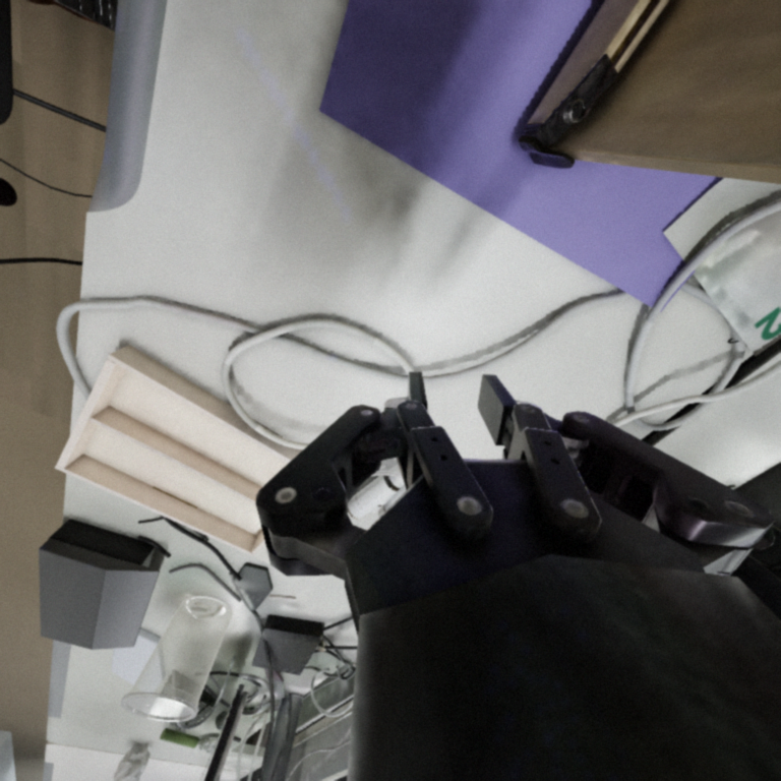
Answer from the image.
The light grey cable at pixel (75, 373): still ahead of the fingertips after they advance 20 centimetres in the direction they face? Yes or no? -> No
Where's pixel (463, 290) relative to you, gripper frame, all three ways? -> 3.0 centimetres to the right; 3.4 centimetres up; 13.6 centimetres forward
Give the two-axis move, ignoring depth, that centers the gripper on pixel (671, 44). -> 11.0 centimetres to the right; 16.6 centimetres up
Which way is the light grey cable at pixel (75, 373), left or right of the gripper jaws? -> Left
Give the horizontal offset in the image from the fingertips to pixel (737, 135). -> 11.1 centimetres to the right
Pixel (671, 44): how far in front of the fingers, along the direction the hand points? -> 6.7 centimetres
